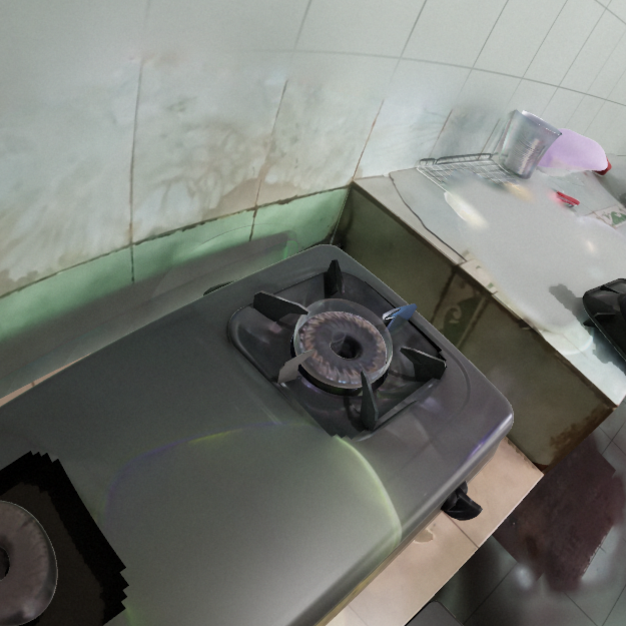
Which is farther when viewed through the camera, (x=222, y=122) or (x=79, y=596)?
(x=222, y=122)

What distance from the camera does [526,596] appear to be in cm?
120.9

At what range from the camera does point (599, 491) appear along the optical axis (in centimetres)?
155.2

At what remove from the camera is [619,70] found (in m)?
1.145

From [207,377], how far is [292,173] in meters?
0.366

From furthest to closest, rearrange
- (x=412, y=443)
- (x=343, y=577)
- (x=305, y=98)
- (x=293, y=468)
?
(x=305, y=98) > (x=412, y=443) > (x=293, y=468) > (x=343, y=577)

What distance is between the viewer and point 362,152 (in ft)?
2.639

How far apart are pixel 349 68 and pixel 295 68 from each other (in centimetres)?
9.4

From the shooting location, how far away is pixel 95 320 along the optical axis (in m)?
0.666

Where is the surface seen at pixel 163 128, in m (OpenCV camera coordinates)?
(-0.185, -0.219, 0.537)

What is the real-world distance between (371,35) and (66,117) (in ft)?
1.360

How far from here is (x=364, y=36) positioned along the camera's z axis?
1.997 ft

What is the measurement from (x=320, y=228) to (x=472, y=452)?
0.518 metres

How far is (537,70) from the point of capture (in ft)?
3.007

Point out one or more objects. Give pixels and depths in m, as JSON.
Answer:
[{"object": "pan support", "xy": [353, 413], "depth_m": 0.538}, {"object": "beaker", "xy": [533, 144], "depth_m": 1.000}]

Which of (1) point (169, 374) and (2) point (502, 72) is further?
(2) point (502, 72)

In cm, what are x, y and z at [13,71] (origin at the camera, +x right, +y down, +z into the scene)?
(-29.6, -23.3, 36.8)

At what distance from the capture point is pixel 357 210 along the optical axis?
86.4 centimetres
